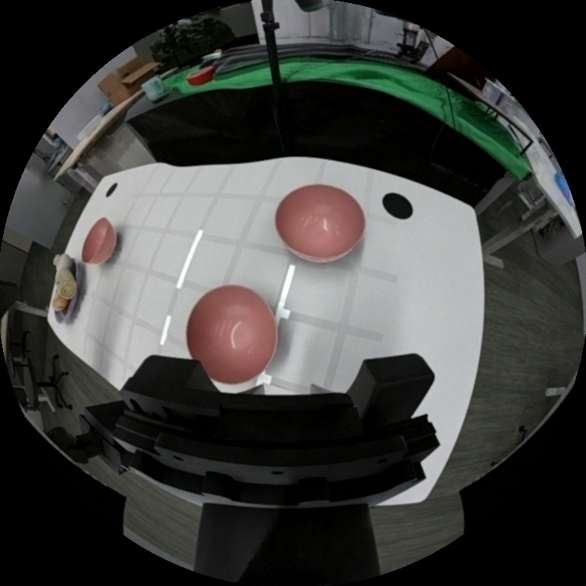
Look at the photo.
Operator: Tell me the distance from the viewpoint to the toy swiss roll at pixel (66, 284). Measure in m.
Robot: about 0.27 metres
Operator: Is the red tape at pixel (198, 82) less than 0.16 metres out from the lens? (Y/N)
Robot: N
